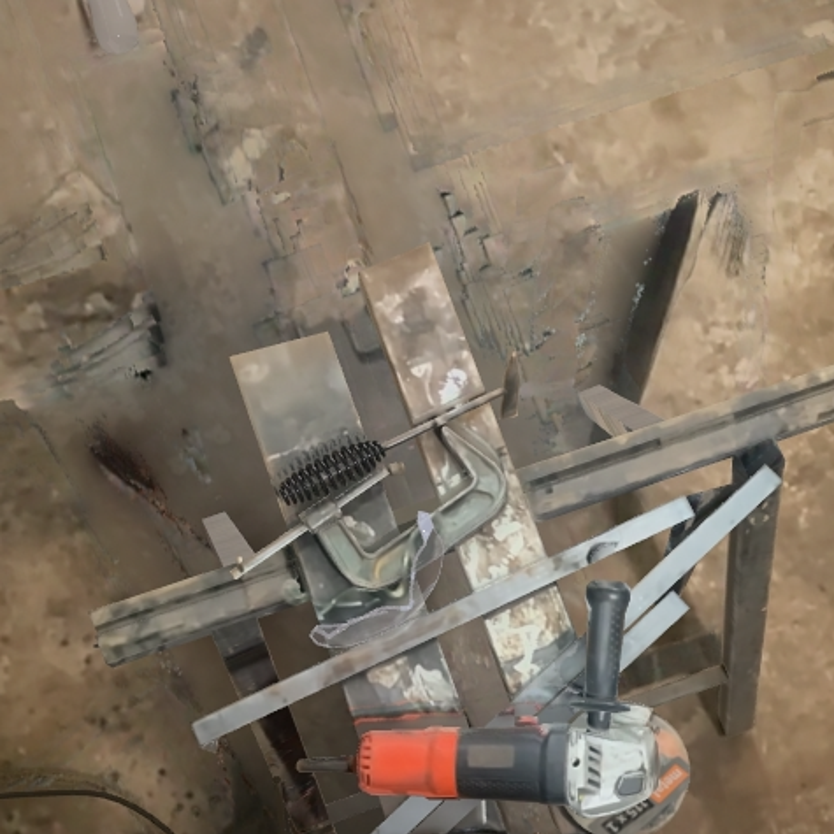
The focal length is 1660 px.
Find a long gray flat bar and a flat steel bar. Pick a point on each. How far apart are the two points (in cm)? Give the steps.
Long gray flat bar: at (650, 520), depth ≈ 153.8 cm
Flat steel bar: at (652, 583), depth ≈ 152.3 cm
Gap across the image ≈ 5.7 cm
Depth gap = 153.8 - 152.3 = 1.5 cm
Distance = sqrt(gap across the image^2 + depth gap^2) = sqrt(5.7^2 + 1.5^2) = 5.9 cm
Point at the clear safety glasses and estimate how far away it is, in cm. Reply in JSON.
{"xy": [329, 638], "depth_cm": 145.3}
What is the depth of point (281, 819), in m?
1.939
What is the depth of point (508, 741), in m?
1.401
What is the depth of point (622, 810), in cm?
138.4
